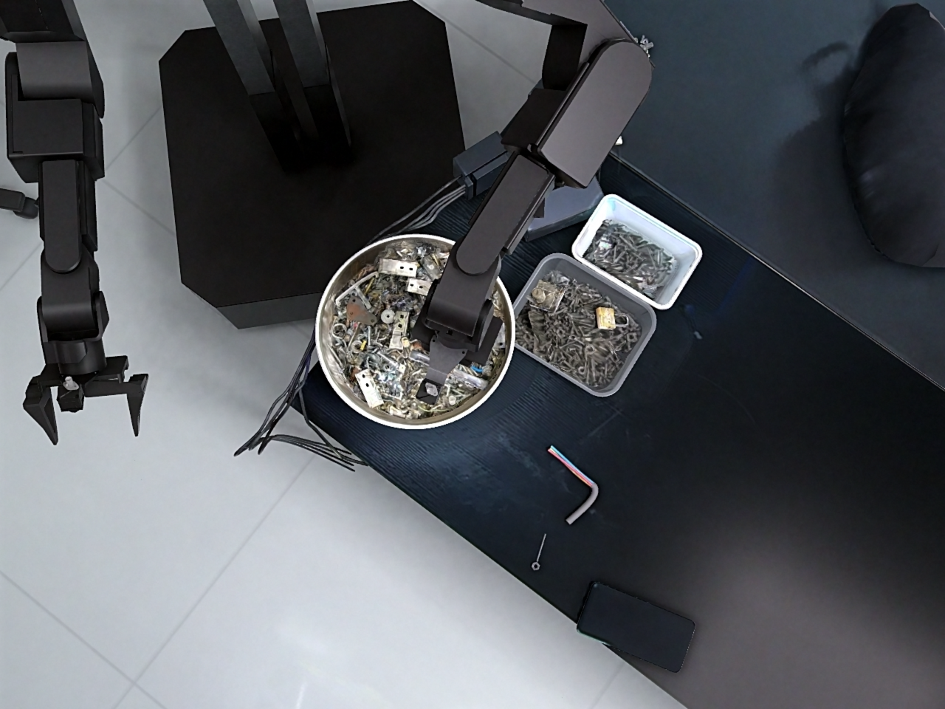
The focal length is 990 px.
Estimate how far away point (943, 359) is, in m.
1.477
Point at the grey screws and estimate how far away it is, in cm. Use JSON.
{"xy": [596, 378], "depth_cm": 145.9}
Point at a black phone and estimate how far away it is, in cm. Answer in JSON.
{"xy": [605, 625], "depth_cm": 139.1}
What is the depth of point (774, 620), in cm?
140.5
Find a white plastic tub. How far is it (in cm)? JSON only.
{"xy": [667, 238], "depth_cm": 146.2}
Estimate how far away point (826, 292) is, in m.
1.494
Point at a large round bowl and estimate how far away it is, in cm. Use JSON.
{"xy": [323, 339], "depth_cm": 138.0}
